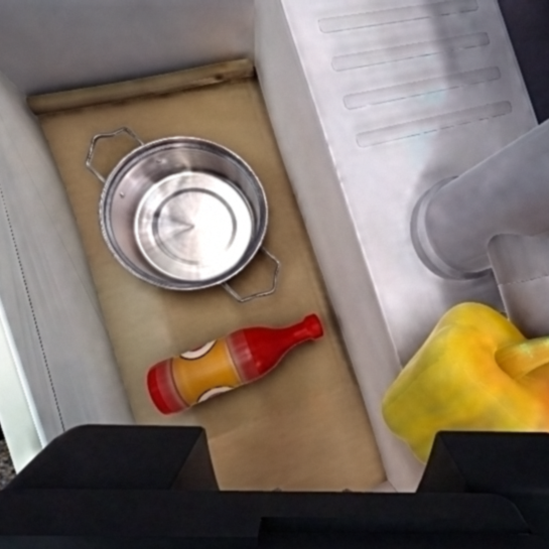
TCP-closest the red bottle or the silver metal container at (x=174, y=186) = the red bottle
pixel (x=123, y=265) vertical alignment error from the gripper axis, hand camera = 8.1 cm up
measured fingertip distance to pixel (x=274, y=223) = 17.5 cm
pixel (x=123, y=265) lateral position vs fingertips = 11.0 cm to the left
jaw tips to pixel (x=123, y=265) forward along the approach axis = 8.4 cm
